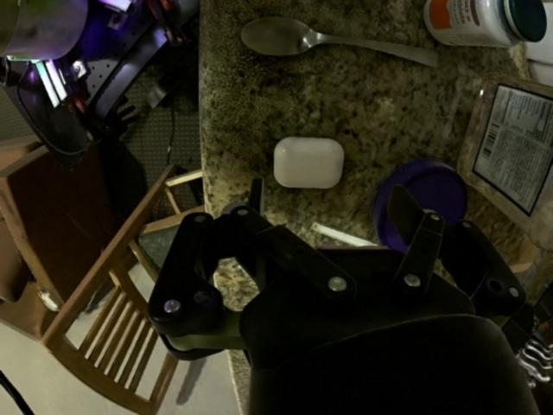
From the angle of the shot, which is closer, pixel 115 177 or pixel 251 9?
pixel 251 9

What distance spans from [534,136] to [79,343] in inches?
57.31

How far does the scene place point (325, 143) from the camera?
0.681ft

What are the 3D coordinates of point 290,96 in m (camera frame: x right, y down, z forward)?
(0.012, -0.093, 0.204)

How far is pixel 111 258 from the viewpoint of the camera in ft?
2.017

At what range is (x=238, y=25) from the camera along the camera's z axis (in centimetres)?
17.3

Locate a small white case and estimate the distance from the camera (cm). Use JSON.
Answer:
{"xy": [321, 169], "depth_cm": 21.5}

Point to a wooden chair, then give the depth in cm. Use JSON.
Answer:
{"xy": [147, 249], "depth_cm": 72.7}

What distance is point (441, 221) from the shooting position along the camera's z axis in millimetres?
111

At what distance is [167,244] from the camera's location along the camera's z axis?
28.00 inches

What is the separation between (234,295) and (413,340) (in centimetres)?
31.4

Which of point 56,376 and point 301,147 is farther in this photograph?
point 56,376

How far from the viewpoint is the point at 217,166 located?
0.236 meters

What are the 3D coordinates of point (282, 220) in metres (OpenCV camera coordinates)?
(0.007, 0.014, 0.267)

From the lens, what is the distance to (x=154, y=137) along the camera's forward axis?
46.08 inches

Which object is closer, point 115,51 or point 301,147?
point 301,147

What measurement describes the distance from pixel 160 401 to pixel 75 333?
60.3 cm

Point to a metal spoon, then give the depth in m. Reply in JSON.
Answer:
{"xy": [259, 34], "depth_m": 0.168}

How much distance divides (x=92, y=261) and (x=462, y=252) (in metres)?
1.411

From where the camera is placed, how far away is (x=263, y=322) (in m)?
0.069
